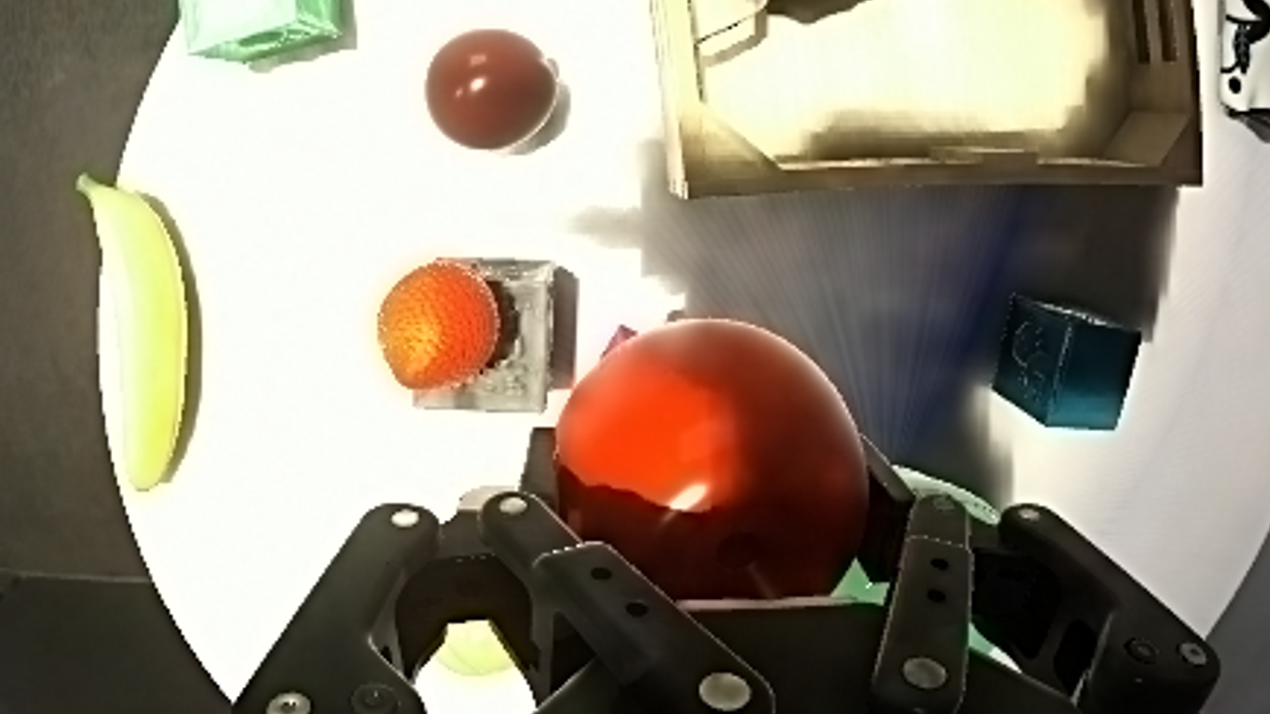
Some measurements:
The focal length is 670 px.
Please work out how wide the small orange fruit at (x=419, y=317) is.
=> 43 mm
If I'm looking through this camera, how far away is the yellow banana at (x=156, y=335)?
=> 285 mm
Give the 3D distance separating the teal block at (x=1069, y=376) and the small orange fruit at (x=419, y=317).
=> 293 mm
